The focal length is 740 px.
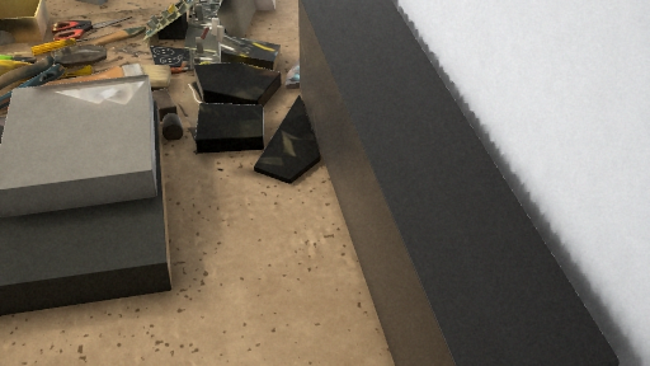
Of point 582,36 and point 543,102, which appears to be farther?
point 543,102

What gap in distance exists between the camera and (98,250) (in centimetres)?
75.4

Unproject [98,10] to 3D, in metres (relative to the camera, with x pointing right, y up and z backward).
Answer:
(-0.383, 0.291, -1.260)

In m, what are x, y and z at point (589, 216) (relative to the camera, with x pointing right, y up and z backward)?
(0.217, -0.028, -0.609)

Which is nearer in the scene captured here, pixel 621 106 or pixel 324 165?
pixel 621 106

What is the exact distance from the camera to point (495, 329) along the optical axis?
541 mm

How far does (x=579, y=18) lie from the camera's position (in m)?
0.579

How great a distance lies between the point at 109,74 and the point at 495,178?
0.622 metres

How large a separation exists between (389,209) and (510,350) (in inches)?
6.67

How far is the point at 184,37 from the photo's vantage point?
1181 mm

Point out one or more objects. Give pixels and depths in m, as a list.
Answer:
- black slab [301,154]: 0.939 m
- dark flat box [42,249]: 0.755 m
- yellow screwdriver [39,47]: 1.136 m
- black box [216,117]: 0.976 m
- light grey box [81,146]: 0.827 m

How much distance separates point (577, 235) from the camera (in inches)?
24.92

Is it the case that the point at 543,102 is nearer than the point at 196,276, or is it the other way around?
the point at 543,102

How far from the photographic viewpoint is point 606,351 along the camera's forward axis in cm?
52.7

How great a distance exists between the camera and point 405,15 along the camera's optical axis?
3.146 ft

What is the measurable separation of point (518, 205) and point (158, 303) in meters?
0.370

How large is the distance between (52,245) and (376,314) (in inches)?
13.25

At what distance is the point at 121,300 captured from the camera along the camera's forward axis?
2.491 ft
